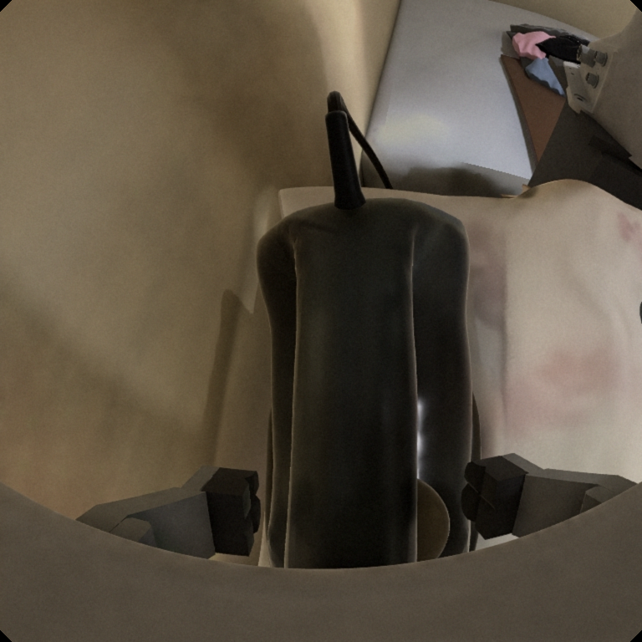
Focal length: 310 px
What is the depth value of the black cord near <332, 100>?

Roughly 10.1 cm

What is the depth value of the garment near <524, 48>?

Roughly 53.4 cm

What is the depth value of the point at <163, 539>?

Roughly 4.4 cm

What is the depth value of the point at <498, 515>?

Roughly 5.5 cm

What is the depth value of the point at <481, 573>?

Roughly 2.0 cm

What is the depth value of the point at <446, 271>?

Roughly 12.1 cm

